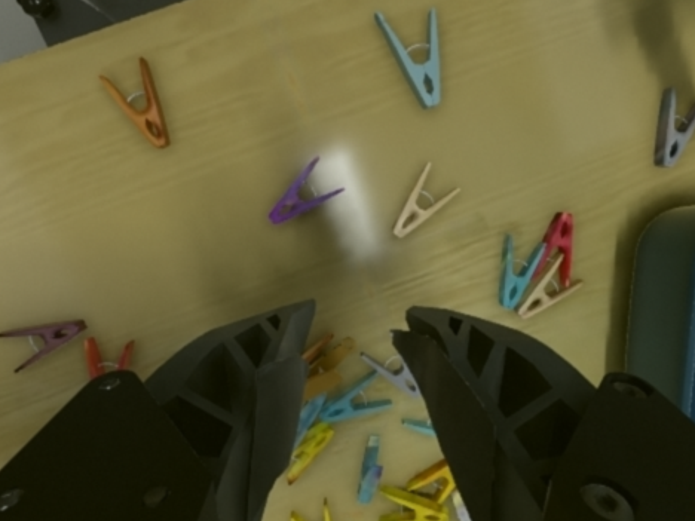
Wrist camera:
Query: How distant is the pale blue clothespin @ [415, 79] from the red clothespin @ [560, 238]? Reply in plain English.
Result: It's about 155 mm.
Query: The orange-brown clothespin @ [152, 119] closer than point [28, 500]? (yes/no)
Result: no
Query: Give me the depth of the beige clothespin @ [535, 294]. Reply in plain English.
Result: The camera is 284 mm from the beige clothespin @ [535, 294].
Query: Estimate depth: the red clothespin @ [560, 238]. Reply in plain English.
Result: Looks like 278 mm.
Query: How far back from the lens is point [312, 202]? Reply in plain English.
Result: Close to 266 mm.
